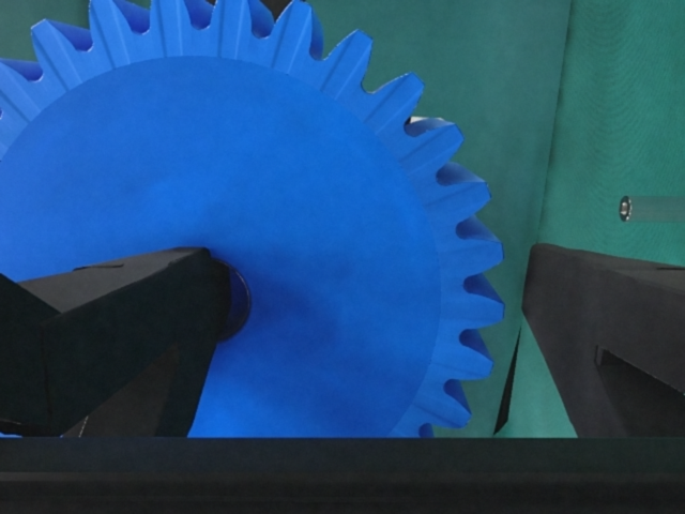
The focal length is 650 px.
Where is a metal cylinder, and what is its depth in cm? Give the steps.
Position in the image: (664, 214)
Endpoints: (651, 196), (651, 222)
Apparent span = 222 - 196 = 26 px
True span ~ 1.2 cm
Depth = focal length * true span / apparent span = 650 * 1.2 / 26 = 30.0 cm
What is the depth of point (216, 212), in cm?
10.2
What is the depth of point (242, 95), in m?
0.10
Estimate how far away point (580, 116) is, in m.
0.50
